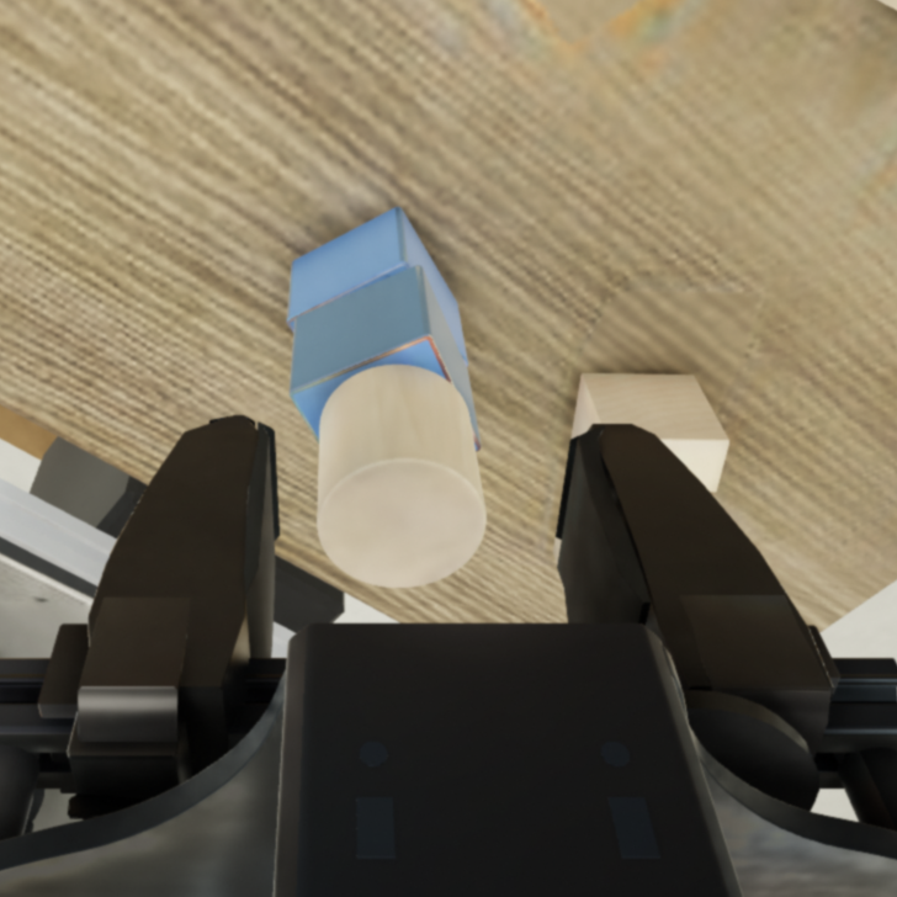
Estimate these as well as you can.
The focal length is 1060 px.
Is the blue block located at (322, 334) left or right of the robot hand?
left
Which is closer to the gripper's jaws: the cylinder located at (408, 467), or the blue wooden cube located at (336, 265)?
cylinder
Fingertips to the spot at (63, 369): how far in meters? Leave out the unit.
0.146
